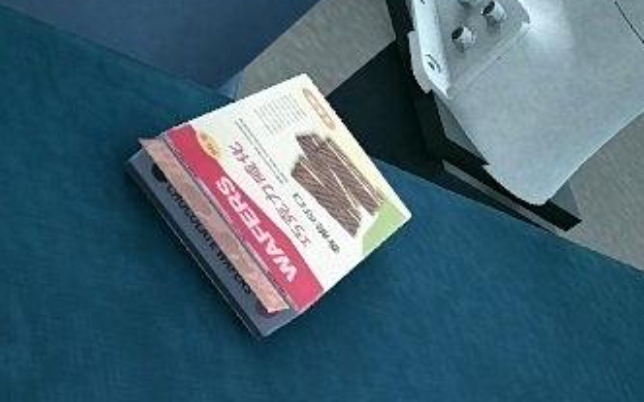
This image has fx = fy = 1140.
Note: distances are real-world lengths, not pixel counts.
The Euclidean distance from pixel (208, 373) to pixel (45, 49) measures 170 millimetres.
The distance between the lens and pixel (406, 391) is 598 millimetres.
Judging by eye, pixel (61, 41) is 552 millimetres from the camera.
